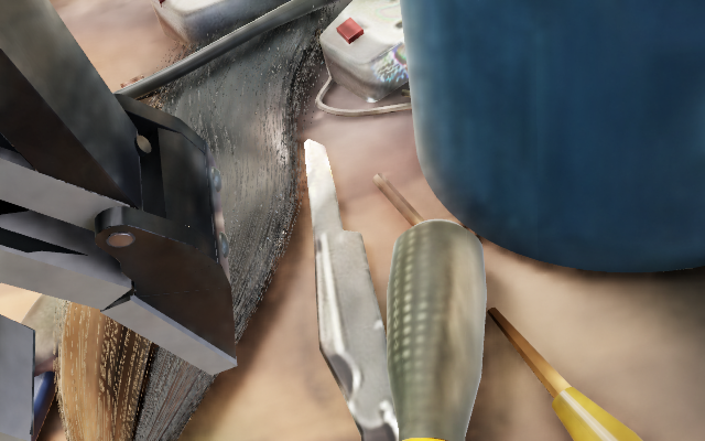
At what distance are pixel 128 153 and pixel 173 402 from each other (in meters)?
0.159

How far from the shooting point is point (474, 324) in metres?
0.259

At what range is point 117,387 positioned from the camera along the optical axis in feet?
0.879

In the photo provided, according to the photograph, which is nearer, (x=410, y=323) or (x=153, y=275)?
(x=153, y=275)

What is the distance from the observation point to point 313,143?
0.356m

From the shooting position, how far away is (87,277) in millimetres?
127

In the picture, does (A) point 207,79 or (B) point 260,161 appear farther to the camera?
(A) point 207,79

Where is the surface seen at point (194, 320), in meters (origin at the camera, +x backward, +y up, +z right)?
(-0.148, -0.018, -0.029)

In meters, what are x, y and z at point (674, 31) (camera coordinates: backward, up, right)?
(-0.214, 0.049, 0.084)

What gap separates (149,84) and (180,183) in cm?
26.3

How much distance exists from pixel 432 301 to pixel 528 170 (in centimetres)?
5.3

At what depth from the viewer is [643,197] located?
0.256 meters

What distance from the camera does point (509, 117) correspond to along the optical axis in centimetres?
25.4

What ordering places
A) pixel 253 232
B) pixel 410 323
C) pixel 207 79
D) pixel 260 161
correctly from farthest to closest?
pixel 207 79, pixel 260 161, pixel 253 232, pixel 410 323

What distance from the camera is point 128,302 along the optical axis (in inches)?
5.35

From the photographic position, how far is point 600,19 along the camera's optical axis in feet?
0.709

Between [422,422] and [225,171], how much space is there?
145 millimetres

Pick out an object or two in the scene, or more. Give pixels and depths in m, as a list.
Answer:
- thin beige wire [370,111]: 0.367 m
- folding knife [342,286]: 0.300 m
